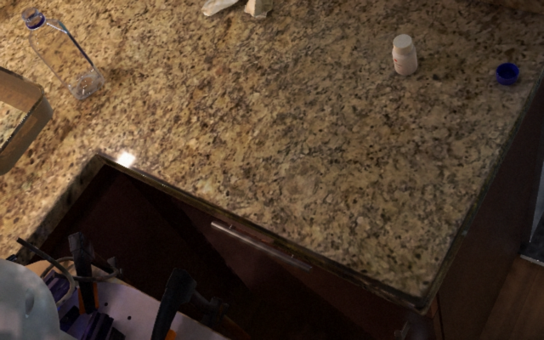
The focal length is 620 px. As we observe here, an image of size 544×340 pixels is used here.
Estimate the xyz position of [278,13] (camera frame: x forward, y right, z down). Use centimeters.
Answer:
(105.7, 1.1, -26.6)

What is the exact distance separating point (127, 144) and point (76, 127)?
0.114m

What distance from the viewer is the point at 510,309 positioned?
152.5cm

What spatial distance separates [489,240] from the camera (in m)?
1.103

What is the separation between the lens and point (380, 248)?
78.8 cm

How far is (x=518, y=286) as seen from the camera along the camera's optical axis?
1.549m

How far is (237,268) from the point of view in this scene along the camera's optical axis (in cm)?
141.1

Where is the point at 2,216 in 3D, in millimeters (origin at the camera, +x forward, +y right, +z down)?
(988, -429, 74)

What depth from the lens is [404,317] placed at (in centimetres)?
100.1

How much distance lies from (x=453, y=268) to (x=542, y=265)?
77.6cm

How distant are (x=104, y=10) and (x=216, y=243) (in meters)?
0.516

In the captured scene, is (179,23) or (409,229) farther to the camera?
(179,23)

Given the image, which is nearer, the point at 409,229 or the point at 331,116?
the point at 409,229

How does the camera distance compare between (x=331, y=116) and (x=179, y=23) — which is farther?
(x=179, y=23)

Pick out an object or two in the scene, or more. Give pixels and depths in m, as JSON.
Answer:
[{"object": "drawer handle", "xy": [233, 233], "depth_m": 0.994}, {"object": "small white pill bottle", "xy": [408, 66], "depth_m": 0.899}, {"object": "clear plastic bottle", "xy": [75, 71], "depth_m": 1.026}, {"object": "glass dish", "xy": [31, 93], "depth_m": 1.089}]

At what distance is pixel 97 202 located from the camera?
3.526 feet

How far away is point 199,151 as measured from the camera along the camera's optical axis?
948mm

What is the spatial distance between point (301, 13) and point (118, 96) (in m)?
0.339
